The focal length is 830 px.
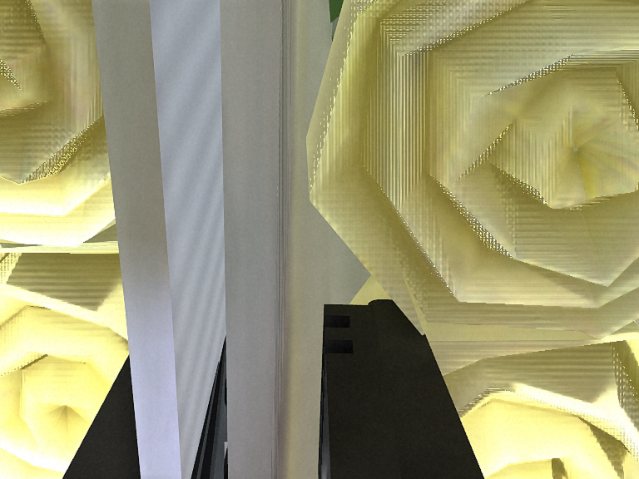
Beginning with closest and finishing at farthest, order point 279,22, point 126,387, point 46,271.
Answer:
point 279,22, point 126,387, point 46,271

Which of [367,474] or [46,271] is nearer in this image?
[367,474]

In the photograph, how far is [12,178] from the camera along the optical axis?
6.5 cm

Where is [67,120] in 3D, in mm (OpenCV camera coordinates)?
(-19, -9, 64)

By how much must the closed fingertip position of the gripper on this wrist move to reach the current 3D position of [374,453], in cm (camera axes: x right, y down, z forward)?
(0.6, 0.0, -2.2)

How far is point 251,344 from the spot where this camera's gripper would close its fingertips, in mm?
33

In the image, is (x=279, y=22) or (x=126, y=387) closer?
(x=279, y=22)

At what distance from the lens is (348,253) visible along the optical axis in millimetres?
280

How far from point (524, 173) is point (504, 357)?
22mm

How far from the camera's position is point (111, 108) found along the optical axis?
34 mm

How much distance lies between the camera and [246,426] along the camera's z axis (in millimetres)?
41

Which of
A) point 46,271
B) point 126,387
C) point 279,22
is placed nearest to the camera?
point 279,22

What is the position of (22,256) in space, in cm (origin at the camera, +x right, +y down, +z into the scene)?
(-2.8, 0.2, 8.0)

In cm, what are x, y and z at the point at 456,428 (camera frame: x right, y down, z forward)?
(0.9, 1.2, 5.2)

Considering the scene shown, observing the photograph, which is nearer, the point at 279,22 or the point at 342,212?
the point at 279,22

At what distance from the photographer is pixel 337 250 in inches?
9.75

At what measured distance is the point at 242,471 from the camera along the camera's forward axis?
0.141 ft

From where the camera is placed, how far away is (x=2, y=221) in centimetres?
7.4

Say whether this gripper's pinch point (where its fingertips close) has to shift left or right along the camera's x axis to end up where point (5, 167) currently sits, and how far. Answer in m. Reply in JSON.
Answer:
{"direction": "left", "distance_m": 0.022}

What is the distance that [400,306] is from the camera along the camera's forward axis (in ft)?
0.206

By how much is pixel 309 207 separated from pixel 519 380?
6.3cm

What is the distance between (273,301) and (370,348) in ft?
0.081

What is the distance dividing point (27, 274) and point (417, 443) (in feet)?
0.144

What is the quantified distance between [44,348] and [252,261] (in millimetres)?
48

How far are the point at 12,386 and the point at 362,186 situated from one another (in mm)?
43

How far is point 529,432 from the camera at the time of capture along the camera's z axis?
0.069 m
